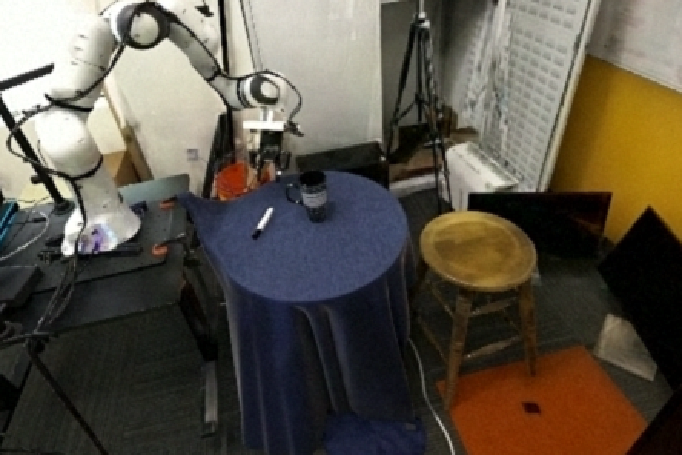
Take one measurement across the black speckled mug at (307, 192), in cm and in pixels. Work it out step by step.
Physical size ~ 15.1 cm
Edges: (307, 170), (307, 218)
Apparent size = 218 - 170 = 48 px
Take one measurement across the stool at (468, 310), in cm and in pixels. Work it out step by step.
Physical size ~ 43.8 cm
Edges: (411, 311), (534, 310)
Apparent size = sqrt((534 - 411)**2 + (311 - 310)**2) = 123 px
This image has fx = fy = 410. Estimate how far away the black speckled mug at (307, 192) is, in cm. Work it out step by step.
Depth = focal length * physical size / apparent size = 410 * 15.1 / 48 = 129.0 cm
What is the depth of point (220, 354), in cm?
181.7
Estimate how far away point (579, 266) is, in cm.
192.4
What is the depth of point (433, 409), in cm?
151.1
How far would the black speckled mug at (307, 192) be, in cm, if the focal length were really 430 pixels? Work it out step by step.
Depth = focal length * physical size / apparent size = 430 * 15.1 / 48 = 135.3 cm
